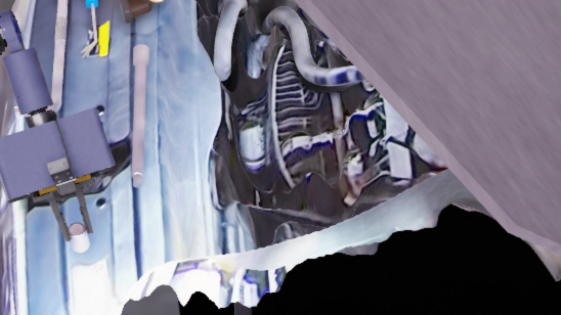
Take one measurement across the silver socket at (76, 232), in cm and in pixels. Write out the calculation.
Physical span ≈ 4.4 cm
Opposite edges: (74, 222), (82, 252)
Span in pixels = sqrt((82 - 74)^2 + (252 - 222)^2) = 31 px
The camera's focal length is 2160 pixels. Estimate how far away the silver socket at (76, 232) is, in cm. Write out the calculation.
Depth = focal length * physical span / span in pixels = 2160 * 4.4 / 31 = 306.6 cm
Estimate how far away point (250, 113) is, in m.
3.264
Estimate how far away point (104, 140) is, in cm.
290.7
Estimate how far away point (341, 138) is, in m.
3.160
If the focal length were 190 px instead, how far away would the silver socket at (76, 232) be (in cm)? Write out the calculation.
Depth = focal length * physical span / span in pixels = 190 * 4.4 / 31 = 27.0 cm
